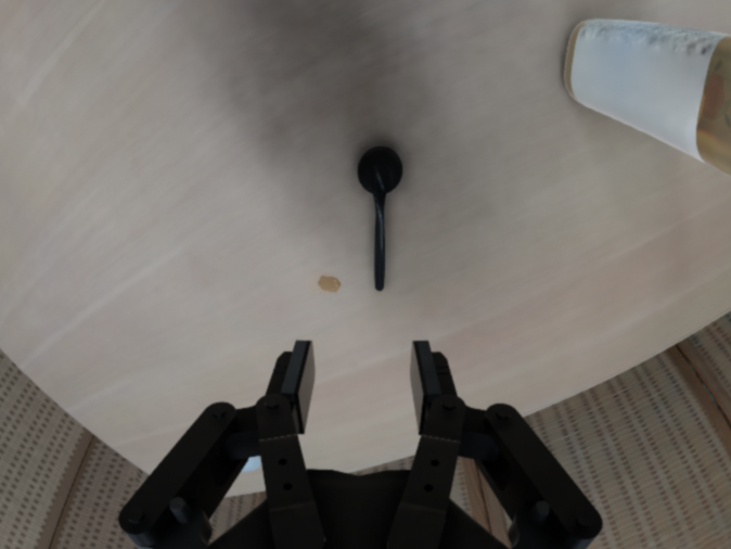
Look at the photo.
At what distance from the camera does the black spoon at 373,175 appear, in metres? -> Approximately 0.264 m.
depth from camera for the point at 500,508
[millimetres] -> Approximately 626 mm.
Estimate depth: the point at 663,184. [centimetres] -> Approximately 26.4 cm.
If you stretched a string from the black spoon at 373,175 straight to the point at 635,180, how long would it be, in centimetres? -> Approximately 21.0 cm.
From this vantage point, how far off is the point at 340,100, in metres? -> Approximately 0.237 m.
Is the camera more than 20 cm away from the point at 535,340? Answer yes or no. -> Yes.
